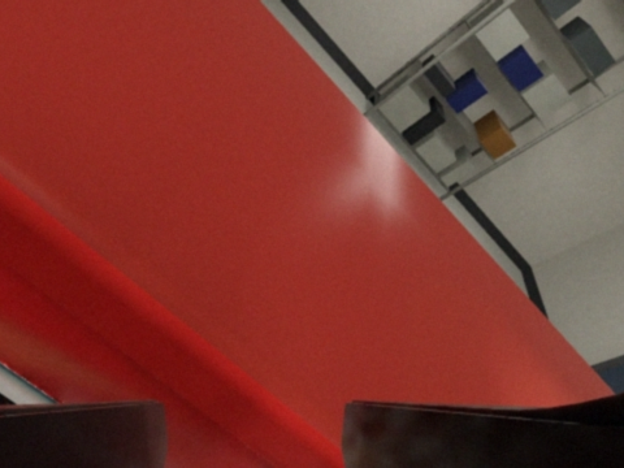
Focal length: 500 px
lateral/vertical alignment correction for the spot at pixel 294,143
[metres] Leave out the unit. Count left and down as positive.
[-0.020, -0.009]

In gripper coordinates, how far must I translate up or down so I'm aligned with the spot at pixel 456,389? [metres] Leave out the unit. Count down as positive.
0.094

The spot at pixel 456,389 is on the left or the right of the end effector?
right

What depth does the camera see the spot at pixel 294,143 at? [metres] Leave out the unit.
0.256

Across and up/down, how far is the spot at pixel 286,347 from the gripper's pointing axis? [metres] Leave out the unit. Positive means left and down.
[-0.011, 0.031]

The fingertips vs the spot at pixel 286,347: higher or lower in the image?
Lower.

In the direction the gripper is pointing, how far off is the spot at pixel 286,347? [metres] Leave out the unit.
0.064

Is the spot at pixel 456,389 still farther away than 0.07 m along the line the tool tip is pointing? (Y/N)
Y.

